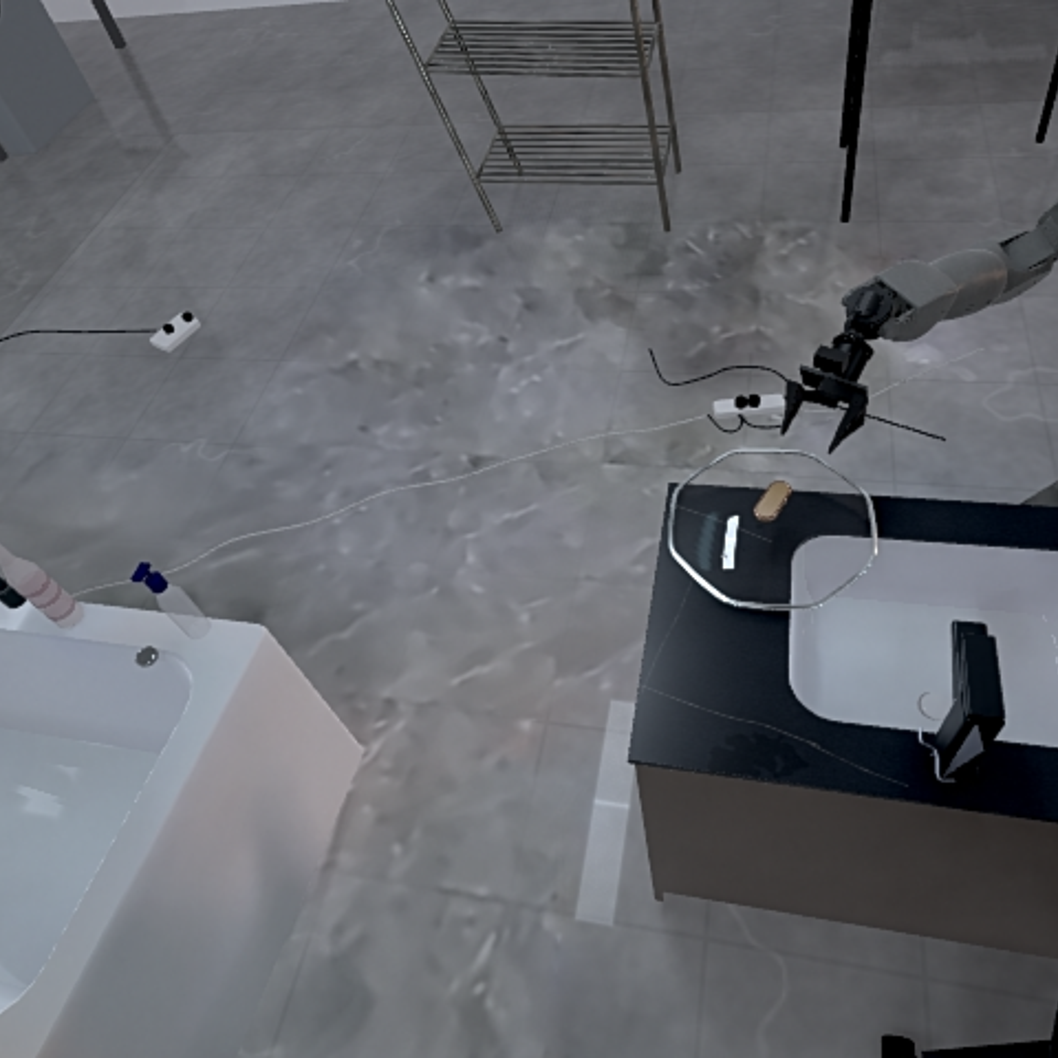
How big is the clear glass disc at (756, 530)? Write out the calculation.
Real size ~ 30.7 cm
Edges: (668, 530), (876, 530)
Apparent size = 876 - 668 = 208 px
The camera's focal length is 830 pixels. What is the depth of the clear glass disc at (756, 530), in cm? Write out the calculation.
Depth = focal length * real size / apparent size = 830 * 30.7 / 208 = 122.5 cm
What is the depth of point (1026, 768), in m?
1.013
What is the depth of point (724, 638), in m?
1.176
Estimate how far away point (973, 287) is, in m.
1.314
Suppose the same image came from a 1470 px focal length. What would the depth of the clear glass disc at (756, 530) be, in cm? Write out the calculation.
Depth = focal length * real size / apparent size = 1470 * 30.7 / 208 = 217.0 cm
